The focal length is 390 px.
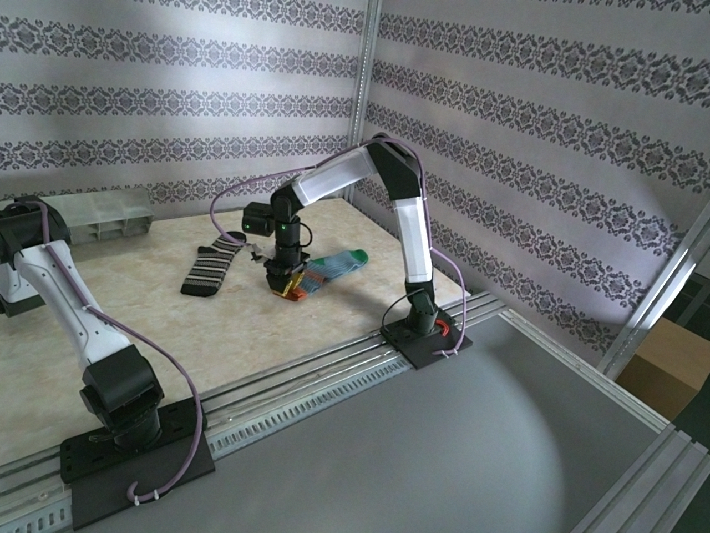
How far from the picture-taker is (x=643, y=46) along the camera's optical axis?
743 millimetres

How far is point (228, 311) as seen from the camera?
916 mm

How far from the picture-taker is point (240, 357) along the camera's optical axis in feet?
2.634

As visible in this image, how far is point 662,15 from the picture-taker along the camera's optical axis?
0.713 meters

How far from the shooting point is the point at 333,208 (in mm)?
1486

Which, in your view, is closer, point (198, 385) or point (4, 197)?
point (198, 385)

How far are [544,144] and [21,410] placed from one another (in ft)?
3.823

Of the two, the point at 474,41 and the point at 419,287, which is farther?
the point at 474,41

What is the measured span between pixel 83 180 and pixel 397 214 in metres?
0.901

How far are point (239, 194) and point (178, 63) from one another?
17.19 inches

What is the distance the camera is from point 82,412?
0.654 metres

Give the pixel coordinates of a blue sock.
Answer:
(311, 278)

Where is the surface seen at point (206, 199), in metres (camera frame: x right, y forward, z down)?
(-0.500, 1.317, -0.224)

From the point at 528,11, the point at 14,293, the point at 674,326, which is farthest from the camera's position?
the point at 674,326

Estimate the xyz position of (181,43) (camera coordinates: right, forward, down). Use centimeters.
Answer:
(-46.8, 105.7, -60.0)

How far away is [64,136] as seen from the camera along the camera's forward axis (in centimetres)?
101.6

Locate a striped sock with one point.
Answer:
[209, 280]

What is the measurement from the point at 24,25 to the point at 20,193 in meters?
0.402

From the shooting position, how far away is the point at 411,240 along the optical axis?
817 millimetres
